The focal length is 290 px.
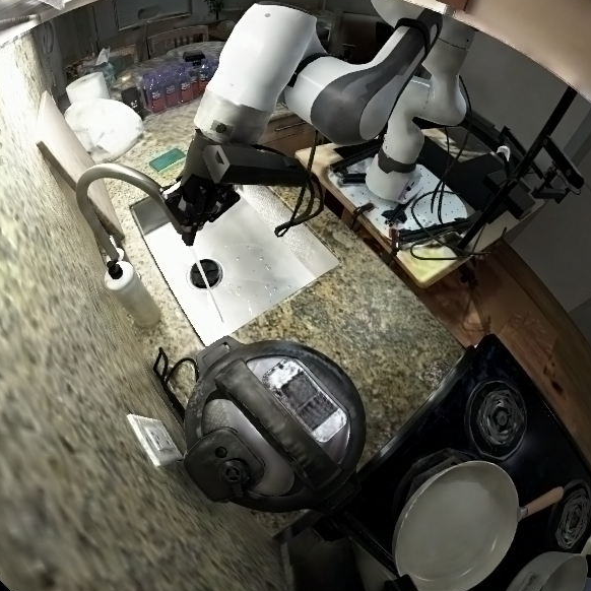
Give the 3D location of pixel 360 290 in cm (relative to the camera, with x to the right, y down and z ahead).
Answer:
(15.6, -1.1, 68.5)

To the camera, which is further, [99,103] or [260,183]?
[99,103]

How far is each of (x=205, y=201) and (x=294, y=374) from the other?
258 mm

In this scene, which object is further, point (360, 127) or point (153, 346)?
point (153, 346)

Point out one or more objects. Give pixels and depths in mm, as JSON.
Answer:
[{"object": "pale pan", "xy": [439, 534], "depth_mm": 371}, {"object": "light cutting board", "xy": [58, 146], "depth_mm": 428}]

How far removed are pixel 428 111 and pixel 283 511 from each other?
0.843m

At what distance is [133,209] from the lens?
2.530 ft

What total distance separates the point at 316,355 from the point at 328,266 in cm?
45.4

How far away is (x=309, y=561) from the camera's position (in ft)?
0.884

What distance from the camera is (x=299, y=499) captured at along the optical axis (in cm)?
27.6

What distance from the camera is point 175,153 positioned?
0.847 m

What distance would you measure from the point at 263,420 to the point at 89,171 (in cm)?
41.3

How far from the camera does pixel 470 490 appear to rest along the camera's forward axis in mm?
413

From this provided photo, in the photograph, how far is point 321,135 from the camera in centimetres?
136.3

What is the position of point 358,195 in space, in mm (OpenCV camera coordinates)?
(208, -329, 904)

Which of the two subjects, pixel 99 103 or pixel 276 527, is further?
pixel 99 103

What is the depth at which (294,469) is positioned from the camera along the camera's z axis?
287 mm

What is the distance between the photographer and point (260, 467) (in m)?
0.278
